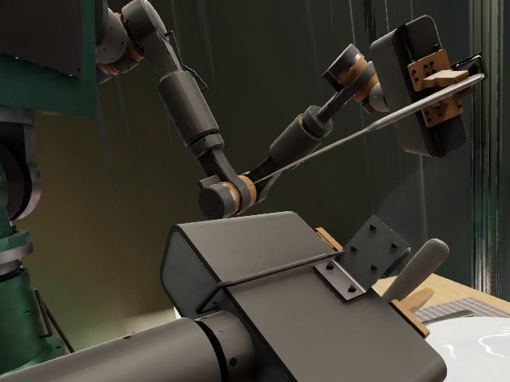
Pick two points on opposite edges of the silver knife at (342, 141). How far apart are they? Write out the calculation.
True span ≈ 22.4 cm
Edge pixels: (250, 185), (484, 74)
Apparent span = √((484 − 250)² + (185 − 74)²) = 259 px
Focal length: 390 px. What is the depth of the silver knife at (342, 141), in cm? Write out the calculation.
Depth = focal length × true span ÷ apparent span = 390 × 22.4 ÷ 259 = 33.7 cm
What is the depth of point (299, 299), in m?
0.20
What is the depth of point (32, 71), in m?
0.41
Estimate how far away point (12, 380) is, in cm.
12.6
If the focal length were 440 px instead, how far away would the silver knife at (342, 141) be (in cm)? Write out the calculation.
Depth = focal length × true span ÷ apparent span = 440 × 22.4 ÷ 259 = 38.1 cm
